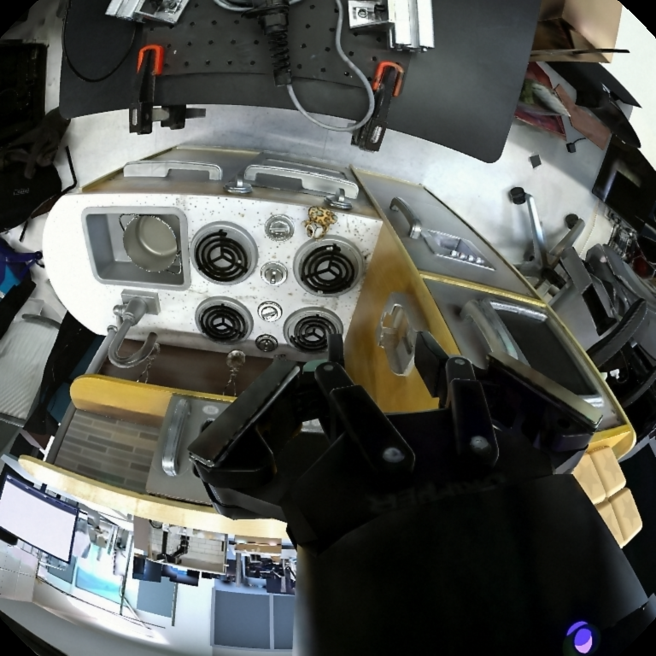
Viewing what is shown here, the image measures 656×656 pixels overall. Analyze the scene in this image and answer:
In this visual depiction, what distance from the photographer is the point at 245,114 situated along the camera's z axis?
31.28 inches

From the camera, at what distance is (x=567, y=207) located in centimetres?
100.8

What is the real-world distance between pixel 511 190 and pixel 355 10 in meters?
1.086

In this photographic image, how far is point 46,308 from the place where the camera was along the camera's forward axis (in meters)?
0.930

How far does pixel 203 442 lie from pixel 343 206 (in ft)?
1.681

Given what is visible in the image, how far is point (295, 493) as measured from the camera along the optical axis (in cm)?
6.8

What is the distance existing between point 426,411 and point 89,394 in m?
0.583

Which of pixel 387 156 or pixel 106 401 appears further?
pixel 387 156

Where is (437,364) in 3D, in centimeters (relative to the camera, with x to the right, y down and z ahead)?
(5.1, 1.7, 13.3)

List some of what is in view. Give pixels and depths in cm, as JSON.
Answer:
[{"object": "toy leopard", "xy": [322, 224], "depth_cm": 49.1}, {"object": "metal handle", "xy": [320, 184], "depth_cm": 58.3}, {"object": "chair", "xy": [606, 280], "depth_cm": 67.0}]

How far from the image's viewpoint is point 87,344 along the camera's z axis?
730 mm

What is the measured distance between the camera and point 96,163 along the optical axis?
80.8cm

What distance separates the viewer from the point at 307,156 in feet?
2.911

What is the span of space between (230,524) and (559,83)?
1.651m

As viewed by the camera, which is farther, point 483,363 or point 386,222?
point 386,222

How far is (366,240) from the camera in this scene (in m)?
0.536

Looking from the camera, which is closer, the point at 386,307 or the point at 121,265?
the point at 386,307

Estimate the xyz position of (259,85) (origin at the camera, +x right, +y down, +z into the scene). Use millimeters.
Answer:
(-76, -266, 251)
